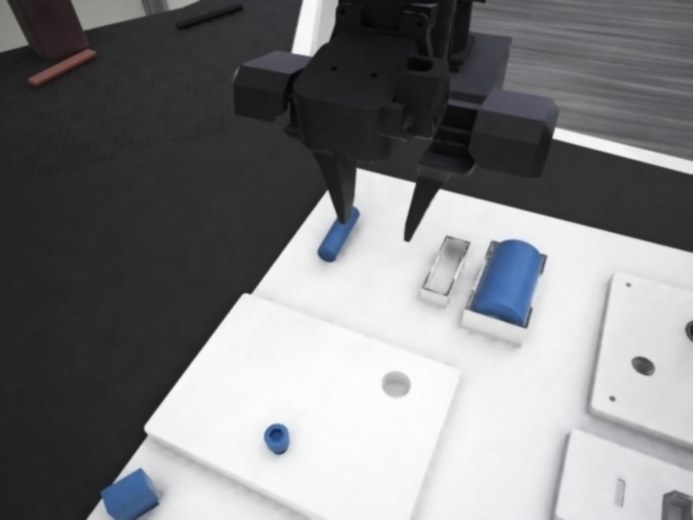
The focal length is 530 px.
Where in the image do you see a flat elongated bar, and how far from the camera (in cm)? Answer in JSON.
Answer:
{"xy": [45, 76], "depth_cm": 59.7}

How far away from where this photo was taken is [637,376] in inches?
12.05

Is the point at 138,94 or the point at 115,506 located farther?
the point at 138,94

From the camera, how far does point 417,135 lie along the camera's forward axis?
0.241 meters

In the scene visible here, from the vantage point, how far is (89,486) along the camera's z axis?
29.2 cm

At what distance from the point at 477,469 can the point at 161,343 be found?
0.214 metres

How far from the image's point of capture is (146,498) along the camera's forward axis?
263mm

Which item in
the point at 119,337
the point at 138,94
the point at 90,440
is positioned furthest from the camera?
the point at 138,94

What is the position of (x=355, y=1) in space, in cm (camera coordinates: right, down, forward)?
(0.4, -12.8, 26.3)

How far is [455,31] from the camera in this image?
0.560 m

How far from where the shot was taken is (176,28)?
26.95 inches

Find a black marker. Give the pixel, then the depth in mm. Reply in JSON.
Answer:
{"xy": [185, 23], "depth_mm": 676}

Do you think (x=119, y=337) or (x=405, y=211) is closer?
(x=119, y=337)

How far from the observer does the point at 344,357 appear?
317 millimetres

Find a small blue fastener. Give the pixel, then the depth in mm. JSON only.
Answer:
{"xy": [278, 439], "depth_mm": 275}

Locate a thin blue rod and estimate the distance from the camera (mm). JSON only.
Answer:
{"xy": [337, 240], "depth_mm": 385}

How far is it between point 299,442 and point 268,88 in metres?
0.199

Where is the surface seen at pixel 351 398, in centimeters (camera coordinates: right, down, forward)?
(0.3, 7.8, 29.9)

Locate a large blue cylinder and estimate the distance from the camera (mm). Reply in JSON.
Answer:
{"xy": [511, 277], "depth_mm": 329}

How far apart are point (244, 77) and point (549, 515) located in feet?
0.950

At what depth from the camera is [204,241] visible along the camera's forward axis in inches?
16.47

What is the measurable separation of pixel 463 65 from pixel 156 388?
46.8 centimetres
